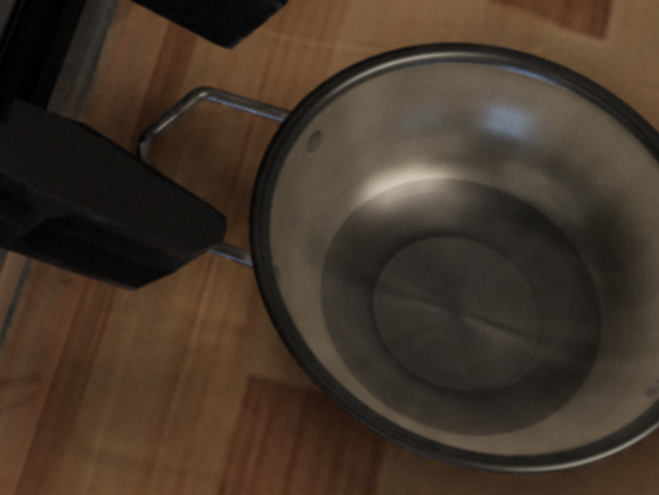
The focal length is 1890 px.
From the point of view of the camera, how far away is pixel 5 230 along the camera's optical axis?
1.075 feet

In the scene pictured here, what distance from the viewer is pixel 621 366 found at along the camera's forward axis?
15.41 inches

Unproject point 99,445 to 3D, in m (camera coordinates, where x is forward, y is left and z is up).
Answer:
(0.373, 0.045, -0.039)

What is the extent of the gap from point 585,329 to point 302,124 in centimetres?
7.6

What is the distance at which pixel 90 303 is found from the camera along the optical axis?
15.27 inches

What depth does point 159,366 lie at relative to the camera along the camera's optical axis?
1.259 ft

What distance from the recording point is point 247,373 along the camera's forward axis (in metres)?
0.39

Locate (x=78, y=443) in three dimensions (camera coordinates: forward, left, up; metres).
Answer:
(0.372, 0.049, -0.039)

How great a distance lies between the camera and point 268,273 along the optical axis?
363mm

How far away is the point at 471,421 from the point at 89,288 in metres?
0.08

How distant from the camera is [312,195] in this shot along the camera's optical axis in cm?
39.5

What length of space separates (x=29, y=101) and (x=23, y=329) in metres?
0.06

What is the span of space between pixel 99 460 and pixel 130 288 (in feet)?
0.12

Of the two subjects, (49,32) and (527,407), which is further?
(527,407)

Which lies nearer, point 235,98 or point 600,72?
point 235,98

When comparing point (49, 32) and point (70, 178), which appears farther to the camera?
point (49, 32)

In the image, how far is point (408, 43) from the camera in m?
0.43

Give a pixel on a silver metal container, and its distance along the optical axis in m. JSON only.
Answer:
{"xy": [542, 235], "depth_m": 0.411}
